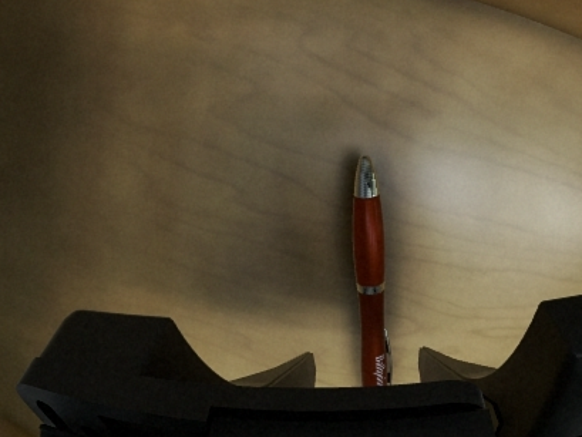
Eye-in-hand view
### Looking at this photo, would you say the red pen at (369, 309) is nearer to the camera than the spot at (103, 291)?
yes

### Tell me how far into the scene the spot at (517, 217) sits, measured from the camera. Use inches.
6.2 inches

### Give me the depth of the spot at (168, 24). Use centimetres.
15.2 centimetres

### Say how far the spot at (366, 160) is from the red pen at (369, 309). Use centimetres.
6.4 centimetres

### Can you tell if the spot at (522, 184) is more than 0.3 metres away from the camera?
no

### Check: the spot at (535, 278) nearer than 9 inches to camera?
yes

